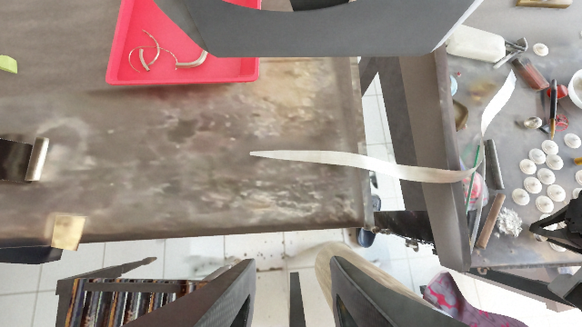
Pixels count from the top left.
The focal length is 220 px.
Going straight from the spot at (146, 67) to the grey steel rod at (495, 164) covers 0.638 m.
Taking depth into account, the long silver strip at (329, 156) and the spot at (496, 326) are 0.773 m apart.
The distance between the camera and the long silver strip at (329, 156) comes out to 0.334 m.
The image puts the spot at (535, 75) at a depth of 0.411 m.
